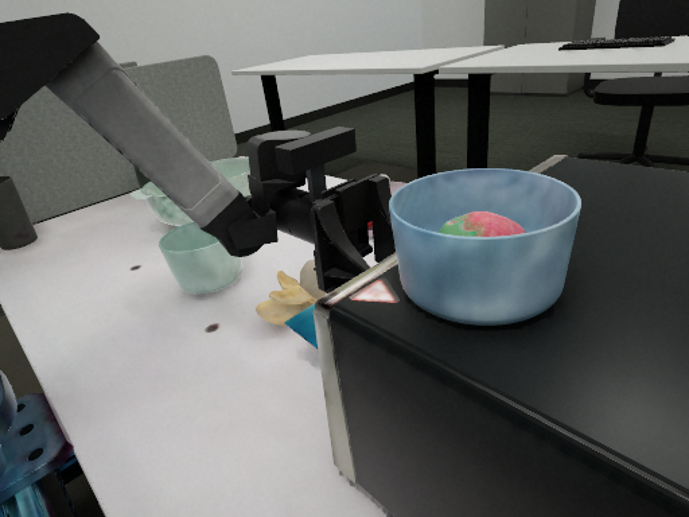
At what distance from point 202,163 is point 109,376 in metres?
0.33

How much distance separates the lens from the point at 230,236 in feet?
1.58

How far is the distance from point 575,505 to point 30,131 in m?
1.32

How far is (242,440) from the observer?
1.521 feet

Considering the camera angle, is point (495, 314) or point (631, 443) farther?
point (495, 314)

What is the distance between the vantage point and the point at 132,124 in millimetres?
402

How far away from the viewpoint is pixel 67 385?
0.57 meters

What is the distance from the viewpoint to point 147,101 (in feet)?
1.32

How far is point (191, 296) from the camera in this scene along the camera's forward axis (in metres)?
0.73

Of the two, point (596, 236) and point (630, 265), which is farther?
point (596, 236)

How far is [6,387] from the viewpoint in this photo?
1.480 feet

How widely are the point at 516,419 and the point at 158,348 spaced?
538 mm

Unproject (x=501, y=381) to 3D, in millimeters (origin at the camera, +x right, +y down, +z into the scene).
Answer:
(79, 62, 224)

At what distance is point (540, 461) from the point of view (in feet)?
0.68

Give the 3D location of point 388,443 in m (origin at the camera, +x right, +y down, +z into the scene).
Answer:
(0.031, 0.131, 0.314)

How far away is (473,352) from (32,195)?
1255 mm

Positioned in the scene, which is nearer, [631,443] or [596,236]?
[631,443]
